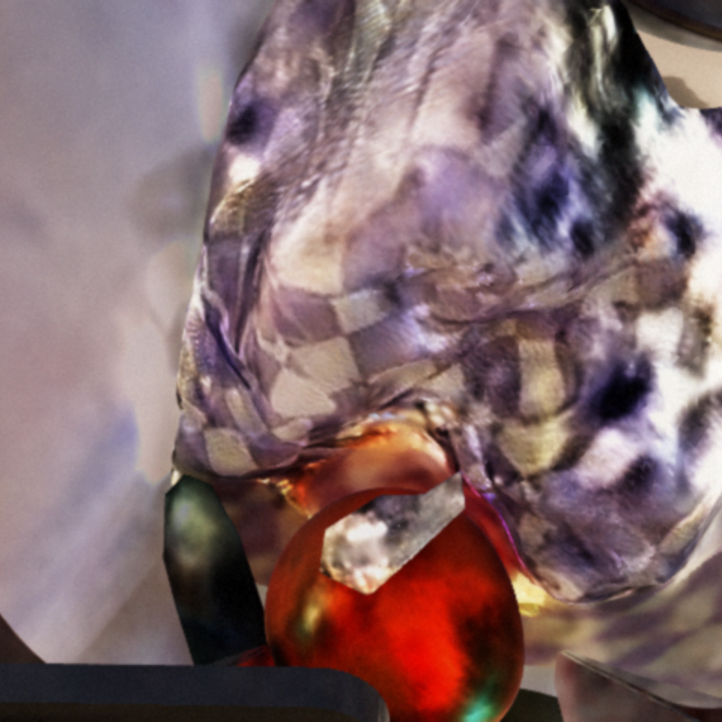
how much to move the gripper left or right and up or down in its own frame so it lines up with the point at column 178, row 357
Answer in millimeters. 68 mm left, 70 mm up
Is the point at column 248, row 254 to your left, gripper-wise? Yes
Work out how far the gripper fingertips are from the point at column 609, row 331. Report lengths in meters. ~0.100 m
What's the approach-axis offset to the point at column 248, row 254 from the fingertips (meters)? ~0.027 m
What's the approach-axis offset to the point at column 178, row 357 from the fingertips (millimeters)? ~40 mm
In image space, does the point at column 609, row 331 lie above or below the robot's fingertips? Above
